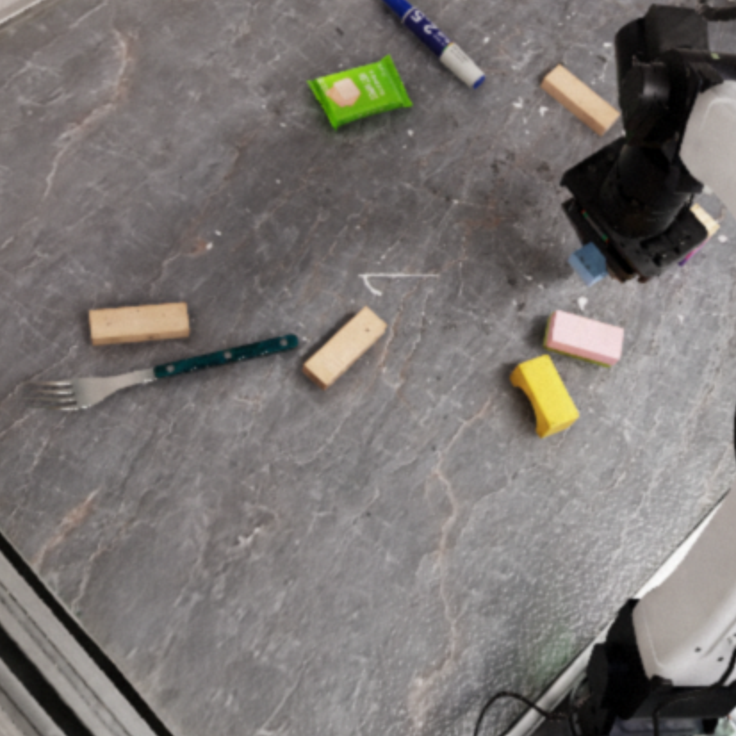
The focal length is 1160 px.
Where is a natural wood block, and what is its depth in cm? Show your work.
Pixel: (585, 102)
Endpoints: (549, 74), (611, 125)
Size in the image = √((611 − 549)² + (125 − 74)²) = 80 px
Actual size ≈ 7.6 cm
Distance from the camera = focal length × actual size ÷ size in the image = 1160 × 7.6 ÷ 80 = 110.2 cm
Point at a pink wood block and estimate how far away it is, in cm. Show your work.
Pixel: (588, 337)
Endpoints: (549, 327), (621, 348)
Size in the image = √((621 − 549)² + (348 − 327)²) = 75 px
Actual size ≈ 6.3 cm
Distance from the camera = focal length × actual size ÷ size in the image = 1160 × 6.3 ÷ 75 = 97.4 cm
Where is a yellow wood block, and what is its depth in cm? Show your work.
Pixel: (549, 421)
Endpoints: (527, 362), (561, 430)
Size in the image = √((561 − 527)² + (430 − 362)²) = 76 px
Actual size ≈ 6.2 cm
Distance from the camera = focal length × actual size ÷ size in the image = 1160 × 6.2 ÷ 76 = 94.6 cm
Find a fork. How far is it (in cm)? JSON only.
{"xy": [98, 389], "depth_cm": 88.9}
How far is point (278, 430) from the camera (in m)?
0.908
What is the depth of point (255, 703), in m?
0.821
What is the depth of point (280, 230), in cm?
98.0
